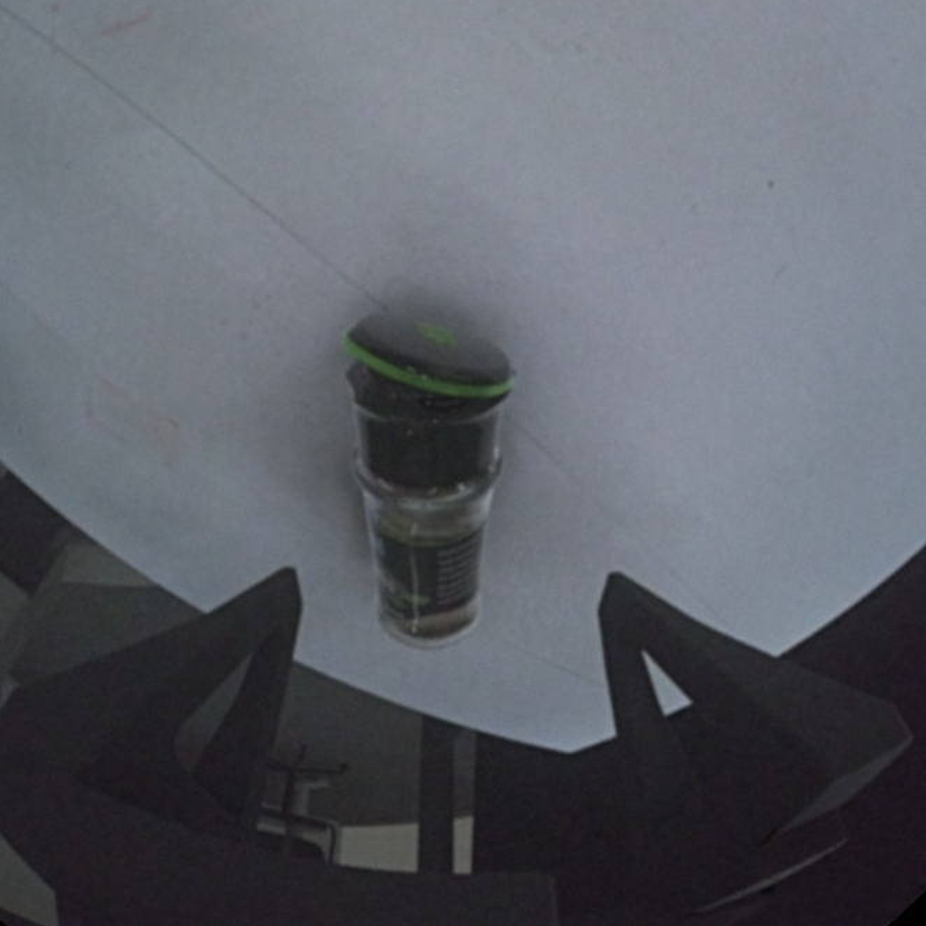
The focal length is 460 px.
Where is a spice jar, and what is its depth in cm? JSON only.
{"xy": [410, 386], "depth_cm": 10.1}
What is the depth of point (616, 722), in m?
0.086
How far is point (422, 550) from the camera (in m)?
0.122
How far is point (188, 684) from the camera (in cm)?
5.5
